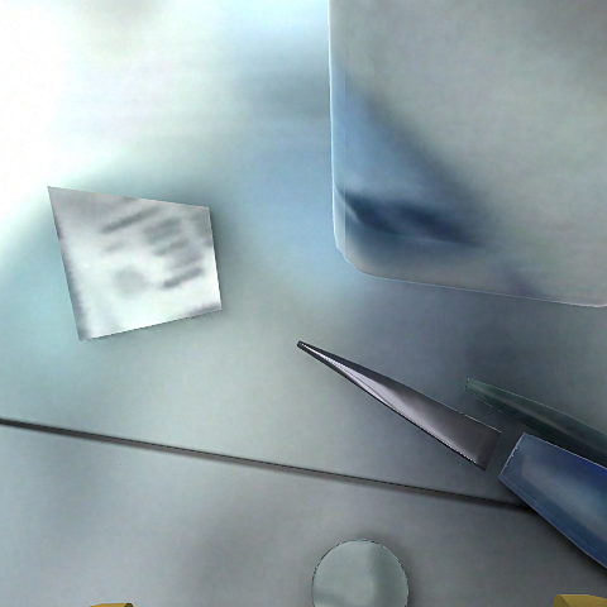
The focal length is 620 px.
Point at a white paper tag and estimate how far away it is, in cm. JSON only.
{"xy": [166, 253], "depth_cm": 17.0}
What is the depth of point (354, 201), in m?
0.141
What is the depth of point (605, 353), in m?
0.159
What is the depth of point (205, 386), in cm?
15.7
